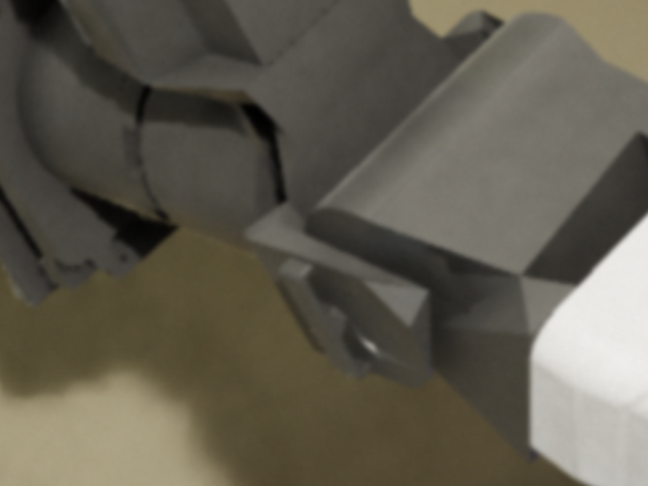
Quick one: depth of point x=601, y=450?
Roughly 0.64 m.
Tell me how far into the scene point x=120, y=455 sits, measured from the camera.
Roughly 1.02 m.
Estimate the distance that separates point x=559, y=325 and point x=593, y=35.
Roughly 0.50 m.
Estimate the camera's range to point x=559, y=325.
Roughly 0.62 m.
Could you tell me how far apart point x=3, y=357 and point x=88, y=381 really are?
Roughly 0.03 m.
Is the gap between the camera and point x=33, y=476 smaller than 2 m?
Yes.
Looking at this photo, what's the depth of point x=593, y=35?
Roughly 1.11 m.
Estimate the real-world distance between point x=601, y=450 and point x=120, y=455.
Roughly 0.41 m.
